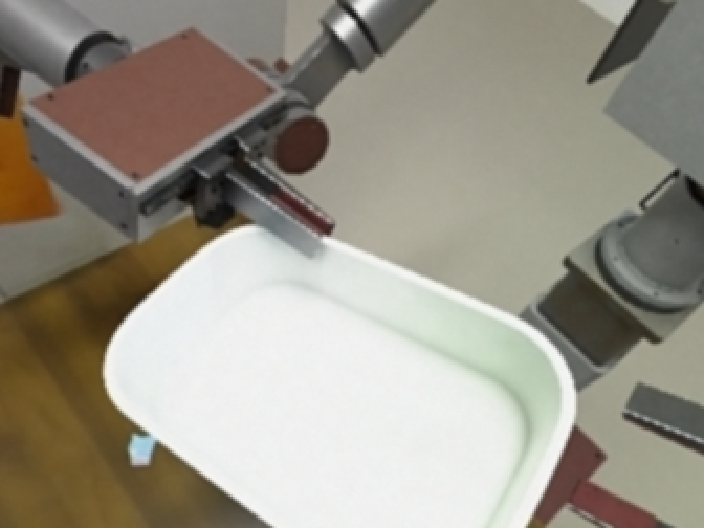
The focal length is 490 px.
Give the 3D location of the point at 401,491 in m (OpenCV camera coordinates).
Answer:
(0.028, 0.134, 0.268)

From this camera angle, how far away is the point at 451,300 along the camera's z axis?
0.292 meters

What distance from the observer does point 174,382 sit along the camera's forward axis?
0.330 meters

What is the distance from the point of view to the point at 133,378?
0.957 ft

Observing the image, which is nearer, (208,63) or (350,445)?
(350,445)

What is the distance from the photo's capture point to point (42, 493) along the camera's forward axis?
57.7 centimetres

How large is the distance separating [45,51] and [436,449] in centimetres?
34.7

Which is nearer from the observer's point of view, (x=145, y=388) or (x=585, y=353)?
(x=145, y=388)

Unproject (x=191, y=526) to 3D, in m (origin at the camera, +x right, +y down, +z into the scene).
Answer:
(-0.211, 0.345, 0.582)

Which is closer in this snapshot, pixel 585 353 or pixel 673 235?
pixel 673 235

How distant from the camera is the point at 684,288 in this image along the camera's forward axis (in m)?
0.596

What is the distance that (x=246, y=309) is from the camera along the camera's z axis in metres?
0.373

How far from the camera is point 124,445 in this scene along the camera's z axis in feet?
2.074

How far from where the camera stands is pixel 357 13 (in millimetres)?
608

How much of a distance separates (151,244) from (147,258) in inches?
1.25

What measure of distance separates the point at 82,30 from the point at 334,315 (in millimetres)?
241

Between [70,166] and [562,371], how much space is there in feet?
0.969
